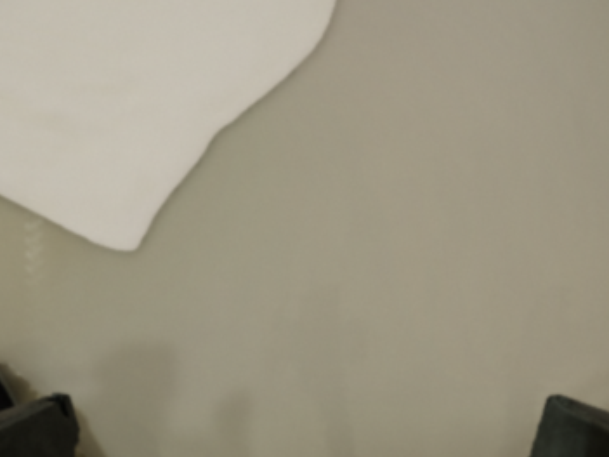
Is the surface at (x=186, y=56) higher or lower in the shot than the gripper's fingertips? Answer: Higher.
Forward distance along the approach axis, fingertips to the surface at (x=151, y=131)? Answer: 32.5 cm.
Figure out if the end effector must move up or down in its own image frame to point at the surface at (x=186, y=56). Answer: Up.
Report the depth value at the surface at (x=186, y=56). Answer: 36.6 cm.
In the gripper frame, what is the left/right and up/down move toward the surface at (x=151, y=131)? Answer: Left: 14.0 cm, then up: 2.7 cm.
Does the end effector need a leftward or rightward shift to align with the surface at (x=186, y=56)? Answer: Left.
